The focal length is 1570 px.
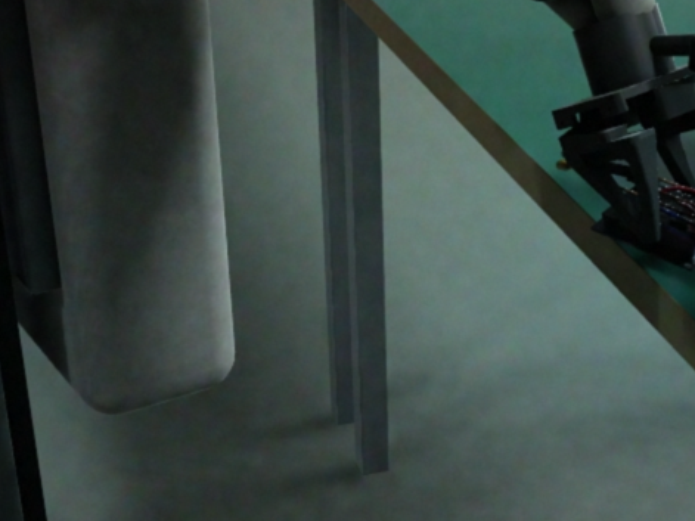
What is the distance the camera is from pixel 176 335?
852 mm

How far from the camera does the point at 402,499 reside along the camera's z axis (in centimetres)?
213.5

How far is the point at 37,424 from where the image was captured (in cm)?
234.7

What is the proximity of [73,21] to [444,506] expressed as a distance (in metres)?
1.454

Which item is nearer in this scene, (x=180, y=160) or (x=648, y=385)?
(x=180, y=160)

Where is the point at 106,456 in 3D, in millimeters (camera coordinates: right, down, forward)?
(-348, 284, 2258)

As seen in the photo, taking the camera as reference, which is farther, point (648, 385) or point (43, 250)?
point (648, 385)

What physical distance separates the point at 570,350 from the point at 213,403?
576 millimetres

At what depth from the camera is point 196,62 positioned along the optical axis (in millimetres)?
799

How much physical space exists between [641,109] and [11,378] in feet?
1.418

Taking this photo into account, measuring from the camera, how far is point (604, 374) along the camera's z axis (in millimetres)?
2426

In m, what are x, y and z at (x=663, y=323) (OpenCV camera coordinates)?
(0.205, 0.041, 1.017)

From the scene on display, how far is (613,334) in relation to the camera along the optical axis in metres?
2.541

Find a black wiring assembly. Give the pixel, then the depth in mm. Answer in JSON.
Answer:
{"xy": [691, 225], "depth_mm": 1009}

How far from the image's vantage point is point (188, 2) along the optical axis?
784 mm

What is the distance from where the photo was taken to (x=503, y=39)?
1.487 meters

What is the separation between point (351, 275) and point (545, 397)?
17.85 inches
